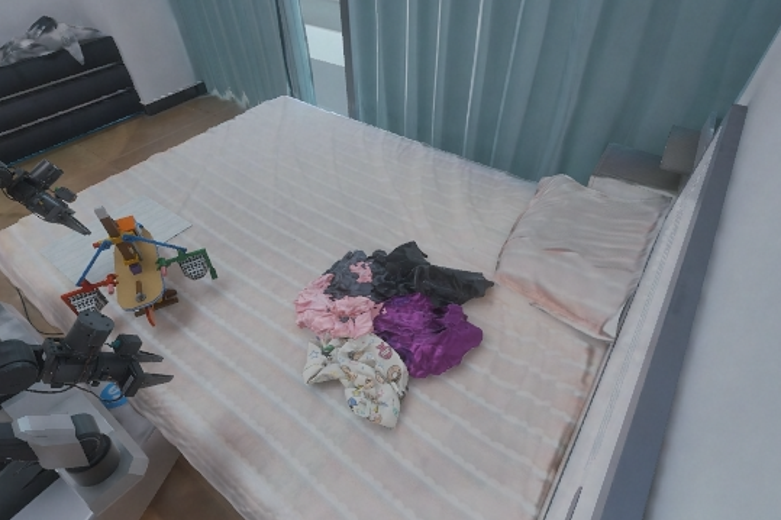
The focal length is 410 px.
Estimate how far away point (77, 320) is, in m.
0.693
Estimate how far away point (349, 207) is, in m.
1.615
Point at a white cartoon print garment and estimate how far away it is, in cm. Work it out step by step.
Pixel: (371, 387)
Edges: (310, 341), (404, 396)
Apparent size = √((404 − 310)² + (396 − 341)²) = 109 px
Real size ≈ 29.5 cm
Depth = focal length × real size ÷ apparent size = 410 × 29.5 ÷ 109 = 111.0 cm
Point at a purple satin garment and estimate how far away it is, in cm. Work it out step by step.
Pixel: (433, 338)
Edges: (395, 295), (458, 366)
Apparent size = √((458 − 395)² + (366 − 295)²) = 95 px
Real size ≈ 26.3 cm
Depth = focal length × real size ÷ apparent size = 410 × 26.3 ÷ 95 = 113.5 cm
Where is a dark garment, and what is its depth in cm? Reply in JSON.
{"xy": [404, 281], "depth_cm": 125.5}
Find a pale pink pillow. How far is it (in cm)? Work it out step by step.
Pixel: (561, 264)
Edges: (517, 218), (641, 271)
Apparent size = √((641 − 517)² + (271 − 218)²) = 135 px
Real size ≈ 41.3 cm
Depth = focal length × real size ÷ apparent size = 410 × 41.3 ÷ 135 = 125.4 cm
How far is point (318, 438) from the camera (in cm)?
98.4
